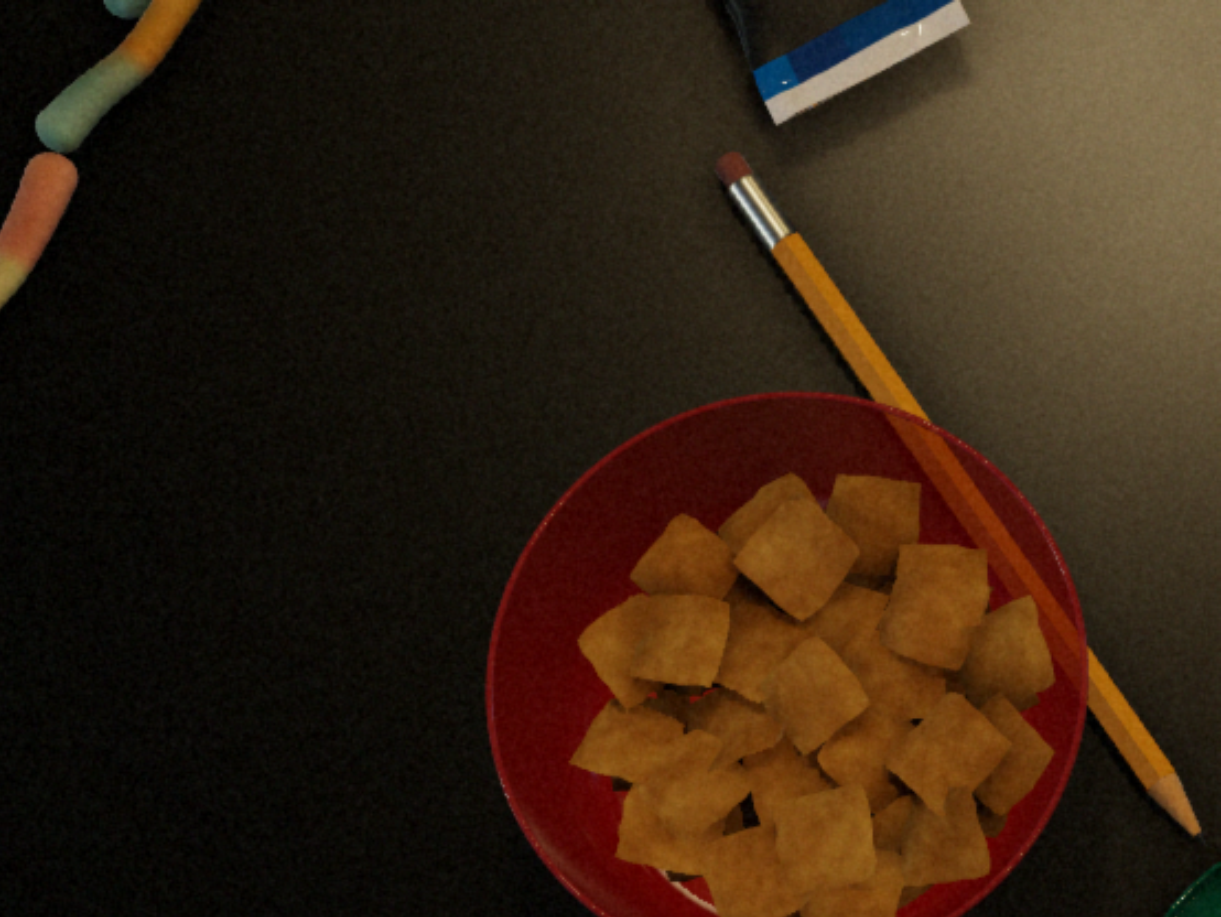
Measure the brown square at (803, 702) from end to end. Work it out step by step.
Actual size ≈ 1.8 cm
Endpoints: (780, 723), (845, 666)
Size in pixels = sqrt((845 - 780)^2 + (723 - 666)^2) = 86 px
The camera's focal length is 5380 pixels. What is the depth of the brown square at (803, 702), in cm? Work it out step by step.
Distance from the camera = focal length * actual size / size in pixels = 5380 * 1.8 / 86 = 112.6 cm
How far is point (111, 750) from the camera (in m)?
1.14
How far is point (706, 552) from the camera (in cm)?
110.8
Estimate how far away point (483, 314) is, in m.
1.16
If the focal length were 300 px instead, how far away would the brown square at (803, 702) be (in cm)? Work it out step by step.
Distance from the camera = focal length * actual size / size in pixels = 300 * 1.8 / 86 = 6.3 cm
